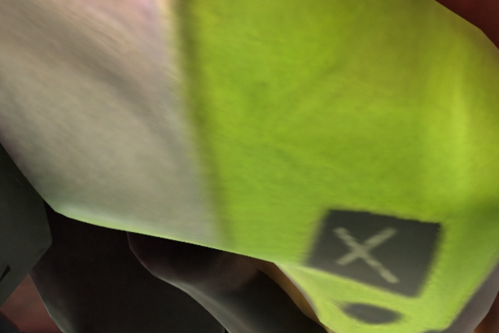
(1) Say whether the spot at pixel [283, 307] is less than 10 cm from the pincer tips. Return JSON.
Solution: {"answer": true}
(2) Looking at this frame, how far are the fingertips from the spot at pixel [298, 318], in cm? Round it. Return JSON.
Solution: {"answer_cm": 6}
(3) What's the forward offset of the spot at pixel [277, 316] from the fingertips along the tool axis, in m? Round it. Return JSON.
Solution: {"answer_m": 0.02}
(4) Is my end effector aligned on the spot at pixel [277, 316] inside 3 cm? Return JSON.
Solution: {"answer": false}
